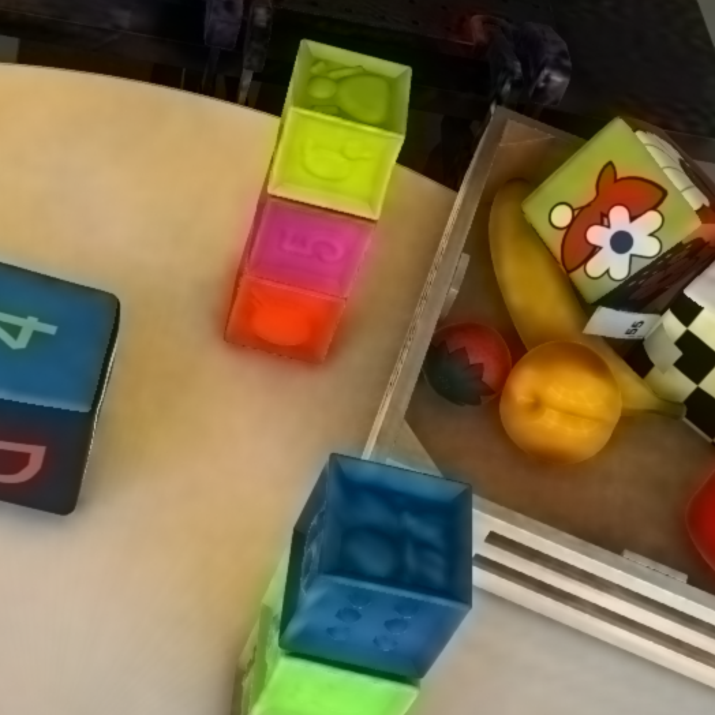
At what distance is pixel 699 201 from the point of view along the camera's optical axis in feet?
2.439

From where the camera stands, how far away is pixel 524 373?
2.309ft

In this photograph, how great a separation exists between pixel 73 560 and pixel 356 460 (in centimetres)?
19.1

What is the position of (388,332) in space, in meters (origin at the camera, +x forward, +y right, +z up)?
(0.771, 0.016, 0.014)

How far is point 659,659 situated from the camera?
67.6 cm

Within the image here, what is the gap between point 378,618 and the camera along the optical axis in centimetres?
48.6

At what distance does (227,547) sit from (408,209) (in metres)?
0.279

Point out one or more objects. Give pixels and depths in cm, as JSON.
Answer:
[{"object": "blue block", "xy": [386, 535], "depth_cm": 48.3}, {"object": "yellow green block", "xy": [318, 139], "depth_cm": 63.1}, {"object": "red block", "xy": [265, 318], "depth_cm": 71.6}, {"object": "blue patterned cube", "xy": [6, 362], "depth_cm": 57.8}]

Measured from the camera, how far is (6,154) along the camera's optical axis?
2.547 feet

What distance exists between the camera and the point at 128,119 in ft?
2.705

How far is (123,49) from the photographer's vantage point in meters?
0.939

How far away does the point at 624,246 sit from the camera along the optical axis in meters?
0.755

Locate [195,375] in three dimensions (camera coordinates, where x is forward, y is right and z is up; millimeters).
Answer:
(712, -85, -9)

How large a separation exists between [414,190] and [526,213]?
0.094m

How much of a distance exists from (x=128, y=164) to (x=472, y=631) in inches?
13.33
